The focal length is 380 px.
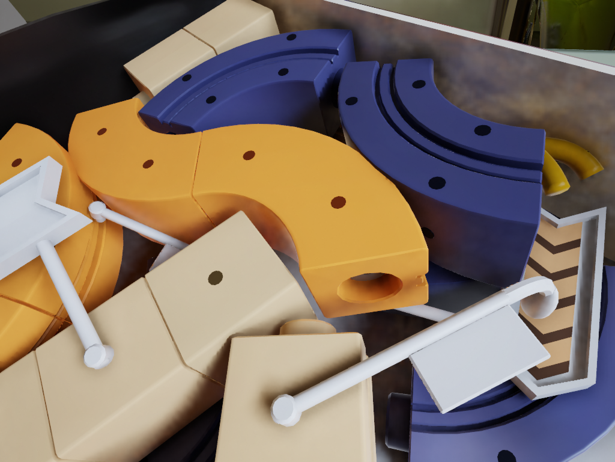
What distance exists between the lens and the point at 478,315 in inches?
3.28

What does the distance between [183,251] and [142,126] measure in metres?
0.073

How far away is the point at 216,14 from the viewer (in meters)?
0.193

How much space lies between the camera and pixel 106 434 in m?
0.096

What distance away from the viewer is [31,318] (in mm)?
122

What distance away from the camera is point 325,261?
0.099m

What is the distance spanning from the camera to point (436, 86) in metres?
0.152

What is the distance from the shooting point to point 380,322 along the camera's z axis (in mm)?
159

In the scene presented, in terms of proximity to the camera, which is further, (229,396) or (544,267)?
(544,267)

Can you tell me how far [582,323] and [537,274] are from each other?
0.017m

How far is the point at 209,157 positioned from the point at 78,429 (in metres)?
0.088

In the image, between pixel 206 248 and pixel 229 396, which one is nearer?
pixel 229 396

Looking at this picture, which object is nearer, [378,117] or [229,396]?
[229,396]

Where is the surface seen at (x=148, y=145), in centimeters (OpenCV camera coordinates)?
(-6.2, -3.4, 15.0)

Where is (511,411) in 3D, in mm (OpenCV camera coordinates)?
(56, 50, 106)

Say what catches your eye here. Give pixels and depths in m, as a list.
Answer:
- white toy post (464, 357): 0.080 m

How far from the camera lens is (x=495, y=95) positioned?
5.34 inches

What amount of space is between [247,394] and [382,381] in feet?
0.245
